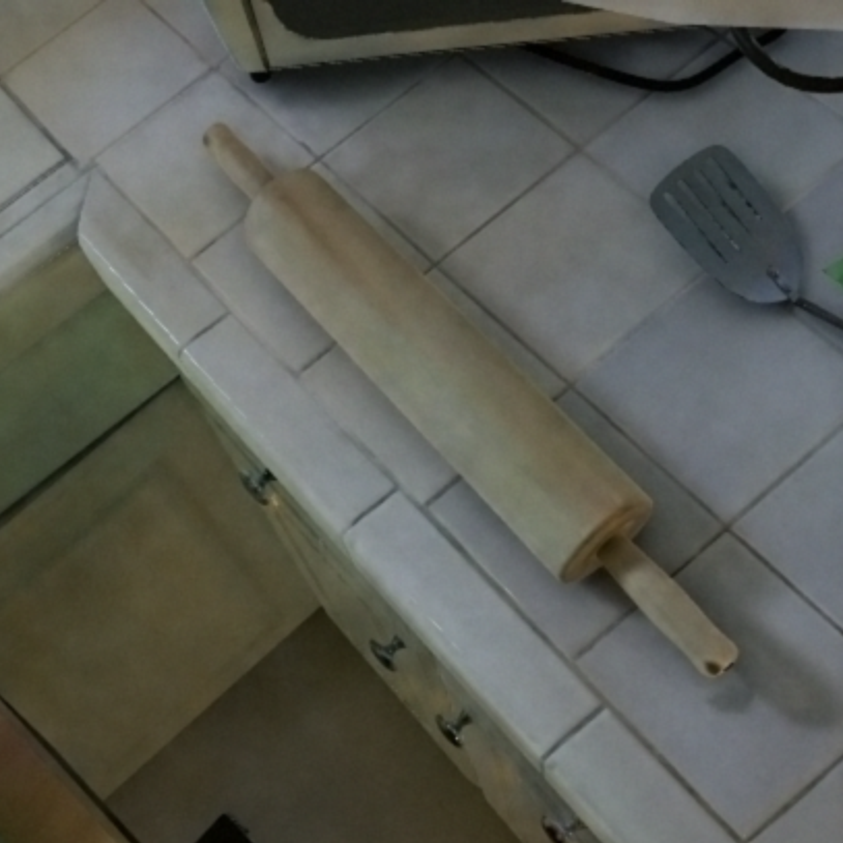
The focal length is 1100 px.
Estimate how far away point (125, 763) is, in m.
1.361
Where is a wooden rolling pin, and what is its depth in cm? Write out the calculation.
Location: (301, 237)
Endpoints: (427, 439), (508, 358)
Apparent size = √((508 - 427)² + (439 - 358)²) = 115 px
Physical size ≈ 5.7 cm
Depth = focal length · physical size / apparent size = 1100 · 5.7 / 115 = 54.5 cm
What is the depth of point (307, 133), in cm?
69.1
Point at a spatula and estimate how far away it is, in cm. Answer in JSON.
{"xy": [765, 276], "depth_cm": 58.1}
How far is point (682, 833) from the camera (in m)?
0.498
